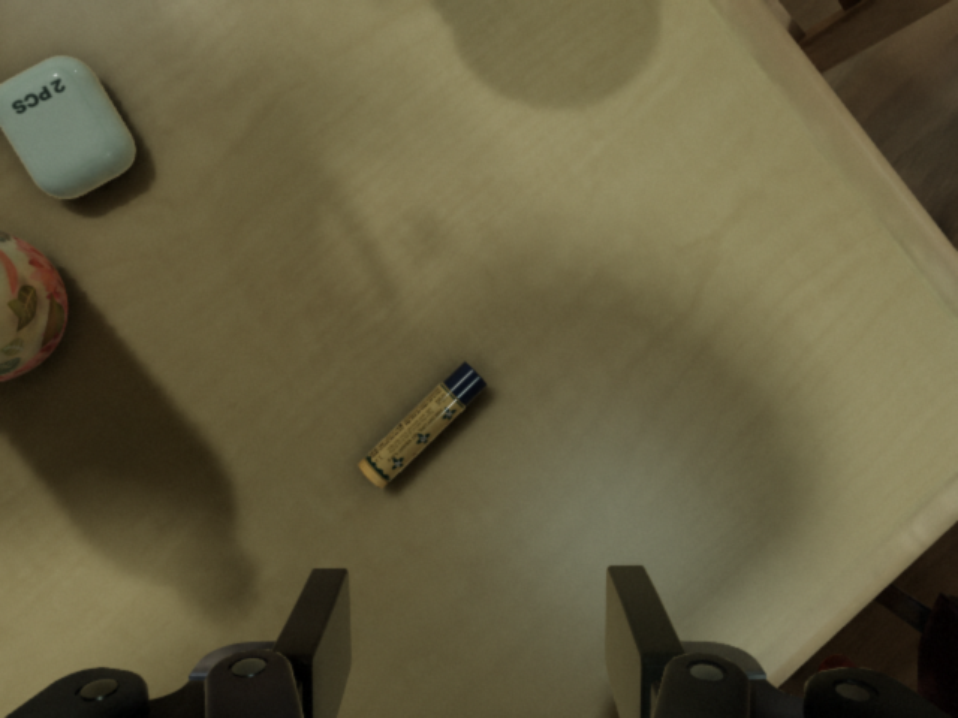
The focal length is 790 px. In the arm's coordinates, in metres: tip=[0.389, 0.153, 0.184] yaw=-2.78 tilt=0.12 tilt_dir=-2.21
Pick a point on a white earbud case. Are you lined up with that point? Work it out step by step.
White earbud case: at (90, 139)
Going straight down, the gripper lands at: (433, 438)
Gap right in the image ≈ -0.142 m
Gap up in the image ≈ 0.128 m
Image right, in the arm's axes = (cos(yaw), sin(yaw)) = (cos(-2.78), sin(-2.78)) = (-0.935, -0.354)
Image up, in the arm's axes = (-sin(yaw), cos(yaw)) = (0.354, -0.935)
Move = gap right * image right + gap up * image up = -0.142 * (-0.935, -0.354) + 0.128 * (0.354, -0.935) = (0.178, -0.069) m
Goal = tip + move = (0.389, 0.153) + (0.178, -0.069) = (0.567, 0.084) m
Length of the move = sqrt(0.178^2 + (-0.069)^2) = 0.191 m
Lined up (within 0.02 m)? 0.191 >= 0.02, so no
